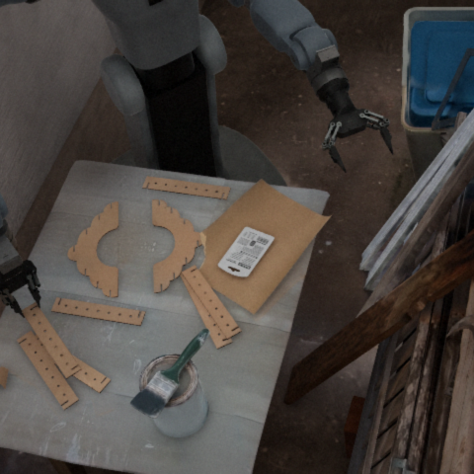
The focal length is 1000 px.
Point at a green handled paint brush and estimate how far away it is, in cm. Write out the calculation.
Location: (149, 396)
Opposite edges: (141, 412), (206, 340)
Span in the image = √((206 - 141)² + (412 - 340)²) = 97 px
Actual span ≈ 17.9 cm
Depth = focal length · actual span / span in the image = 1000 · 17.9 / 97 = 184.5 cm
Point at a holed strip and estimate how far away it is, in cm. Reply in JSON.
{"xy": [47, 377], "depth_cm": 197.8}
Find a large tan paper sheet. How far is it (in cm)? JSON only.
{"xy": [266, 276], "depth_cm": 206.9}
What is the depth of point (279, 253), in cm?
210.3
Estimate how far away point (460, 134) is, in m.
2.357
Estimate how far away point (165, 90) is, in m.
2.273
